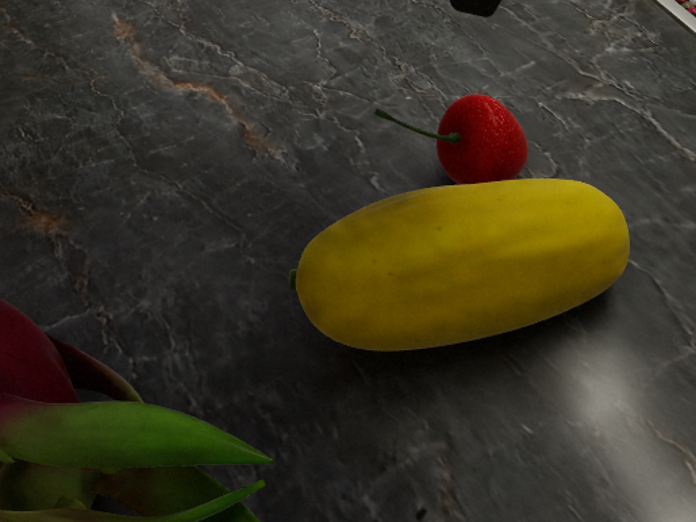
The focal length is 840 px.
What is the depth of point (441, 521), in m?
0.25
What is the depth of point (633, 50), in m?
0.45
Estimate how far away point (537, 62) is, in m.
0.45
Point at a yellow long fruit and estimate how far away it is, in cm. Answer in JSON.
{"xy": [438, 269], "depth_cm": 26.5}
